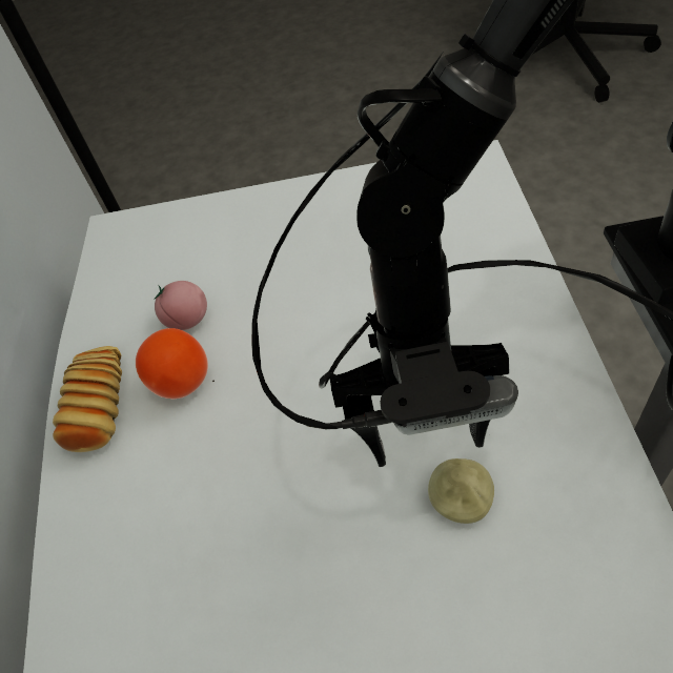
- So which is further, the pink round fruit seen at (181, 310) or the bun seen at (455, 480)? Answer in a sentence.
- That's the pink round fruit.
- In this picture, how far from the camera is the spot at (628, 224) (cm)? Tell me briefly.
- Depth: 69.2 centimetres.
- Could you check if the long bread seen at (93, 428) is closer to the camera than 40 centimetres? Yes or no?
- no
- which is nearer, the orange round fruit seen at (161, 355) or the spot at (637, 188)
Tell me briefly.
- The orange round fruit seen at (161, 355), it seems.
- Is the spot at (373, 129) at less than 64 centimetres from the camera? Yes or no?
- yes
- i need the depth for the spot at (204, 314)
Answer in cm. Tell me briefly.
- Close to 78.2 centimetres.
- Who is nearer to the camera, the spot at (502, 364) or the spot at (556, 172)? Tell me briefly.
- the spot at (502, 364)
